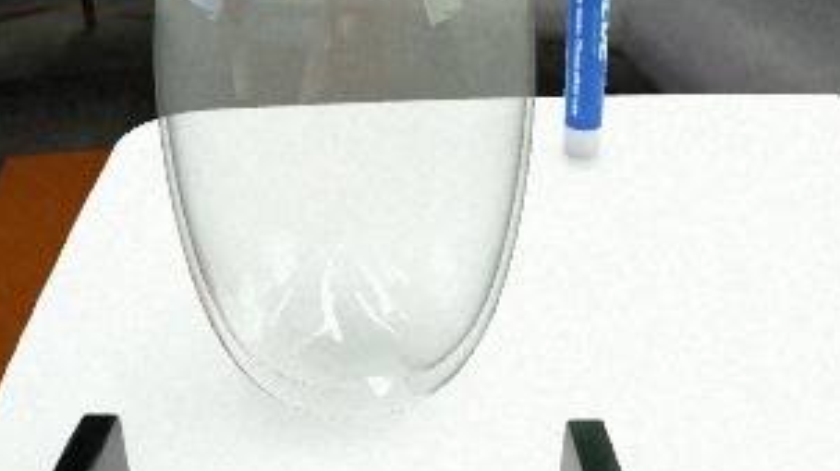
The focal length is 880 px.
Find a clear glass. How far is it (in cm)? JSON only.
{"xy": [364, 134], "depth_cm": 16.3}
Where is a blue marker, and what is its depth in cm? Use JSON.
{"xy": [586, 109], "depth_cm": 34.9}
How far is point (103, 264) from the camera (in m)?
0.290
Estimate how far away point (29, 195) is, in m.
1.684
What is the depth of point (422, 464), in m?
0.210
